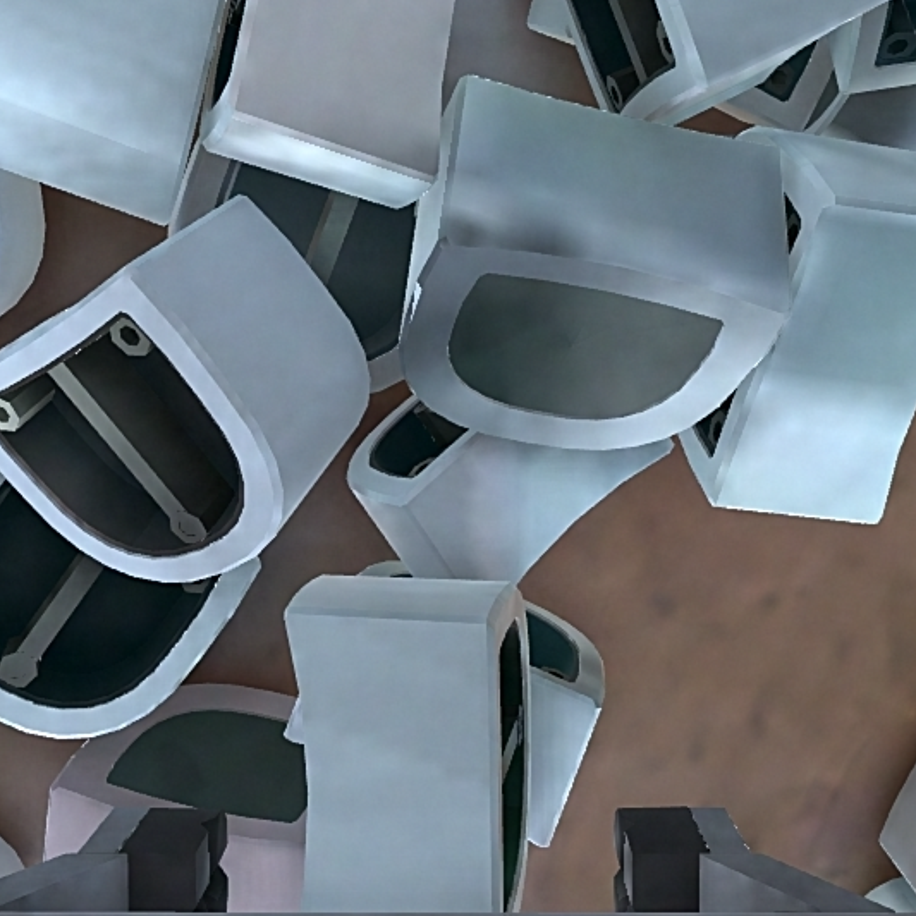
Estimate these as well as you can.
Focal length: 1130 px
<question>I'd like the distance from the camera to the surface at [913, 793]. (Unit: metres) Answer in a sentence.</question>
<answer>The image puts the surface at [913, 793] at a depth of 0.248 m.</answer>
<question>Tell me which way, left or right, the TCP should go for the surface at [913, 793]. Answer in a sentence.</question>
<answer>For alignment with the surface at [913, 793], the direction of travel is right.</answer>
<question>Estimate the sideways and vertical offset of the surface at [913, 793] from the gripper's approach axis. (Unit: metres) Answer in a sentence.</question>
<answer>The alignment correction needed for the surface at [913, 793] in gripper coordinates is 0.104 m to the right and 0.027 m down.</answer>
